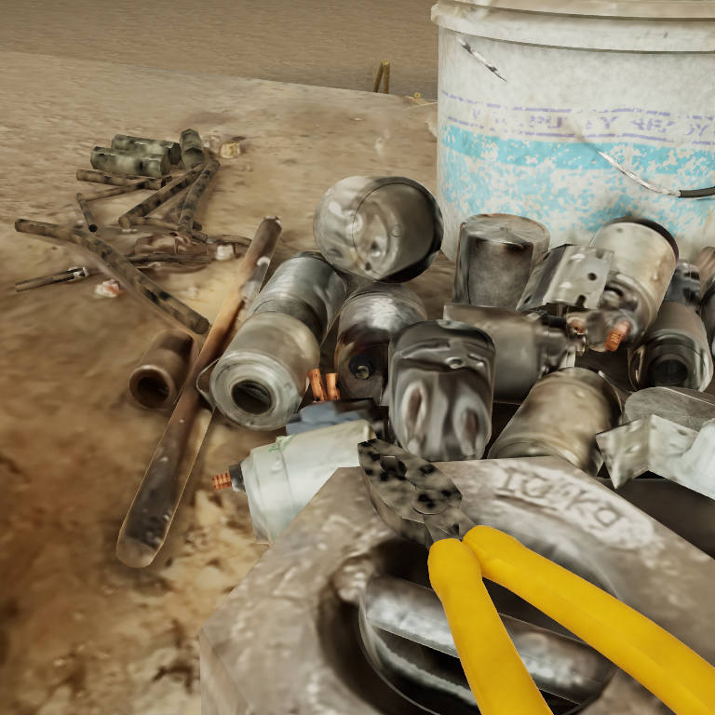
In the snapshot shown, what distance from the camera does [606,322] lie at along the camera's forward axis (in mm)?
470

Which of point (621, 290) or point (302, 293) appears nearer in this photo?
point (621, 290)

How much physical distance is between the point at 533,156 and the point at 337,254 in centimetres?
17.4

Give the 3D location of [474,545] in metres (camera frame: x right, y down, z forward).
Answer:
(0.037, 0.060, 0.249)

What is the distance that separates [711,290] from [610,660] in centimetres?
38.8

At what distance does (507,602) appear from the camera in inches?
11.26

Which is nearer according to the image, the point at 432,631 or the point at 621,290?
the point at 432,631

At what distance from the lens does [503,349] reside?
0.456 m

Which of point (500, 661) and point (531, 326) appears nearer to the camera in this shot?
point (500, 661)

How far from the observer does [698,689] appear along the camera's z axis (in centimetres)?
19.8

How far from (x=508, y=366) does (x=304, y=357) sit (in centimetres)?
12.0

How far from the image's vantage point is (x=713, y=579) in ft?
0.811

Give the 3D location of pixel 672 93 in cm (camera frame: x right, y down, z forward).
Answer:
(21.1, -17.7, 52.5)

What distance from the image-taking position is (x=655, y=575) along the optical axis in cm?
24.9

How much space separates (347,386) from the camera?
0.478 m

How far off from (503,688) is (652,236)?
36.2 cm

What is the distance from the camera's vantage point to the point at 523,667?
20.8cm

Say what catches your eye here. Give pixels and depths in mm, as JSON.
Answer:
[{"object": "bracket", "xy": [620, 456], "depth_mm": 360}, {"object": "dark grey metal cylinder", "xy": [451, 367], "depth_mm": 398}, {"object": "long rusty bar", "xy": [181, 432], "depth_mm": 438}, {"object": "yellow handled pliers", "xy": [646, 648], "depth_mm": 210}, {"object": "small metal socket", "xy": [164, 379], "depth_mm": 476}]
